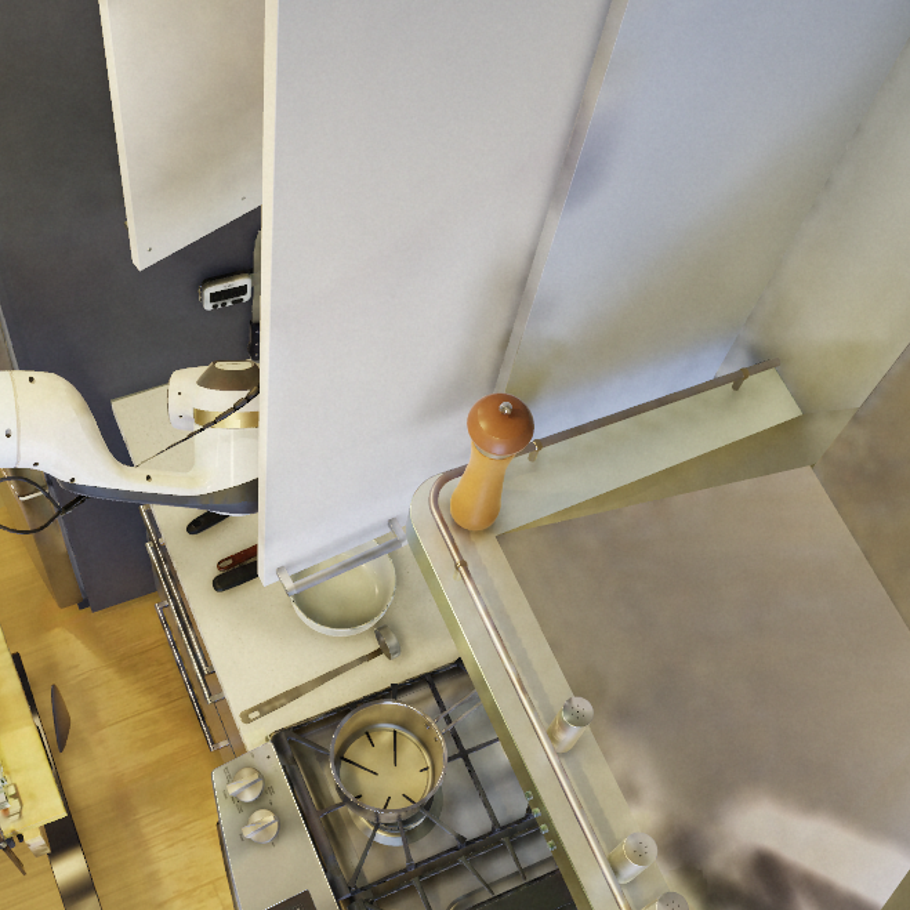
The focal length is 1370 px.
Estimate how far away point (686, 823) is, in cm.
130.0
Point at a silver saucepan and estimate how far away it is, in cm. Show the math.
Position in the image: (414, 738)
Edges: (402, 701), (414, 813)
Span in the image = sqrt((414 - 402)^2 + (813 - 701)^2) = 113 px
Actual span ≈ 16.6 cm
Distance from the camera = focal length * actual span / span in the image = 1370 * 16.6 / 113 = 201.3 cm
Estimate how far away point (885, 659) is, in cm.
113.8
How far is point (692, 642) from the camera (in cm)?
128.3
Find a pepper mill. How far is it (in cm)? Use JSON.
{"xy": [481, 482], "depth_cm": 137.7}
